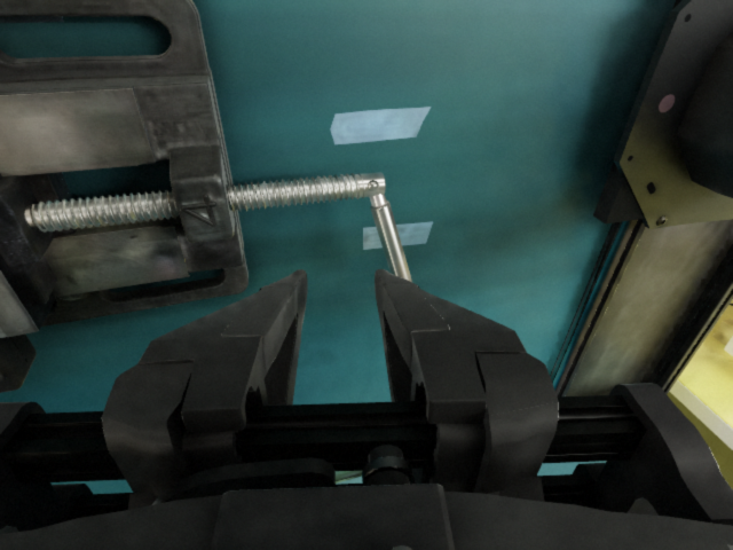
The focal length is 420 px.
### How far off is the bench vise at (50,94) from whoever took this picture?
Depth: 167 millimeters.

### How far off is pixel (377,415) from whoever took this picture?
Depth: 91 millimeters.

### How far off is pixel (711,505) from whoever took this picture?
Depth: 74 millimeters.

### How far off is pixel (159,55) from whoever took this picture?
Depth: 191 millimeters.

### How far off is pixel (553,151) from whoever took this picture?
Depth: 291 millimeters.

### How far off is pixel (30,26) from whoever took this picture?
Depth: 177 millimeters.

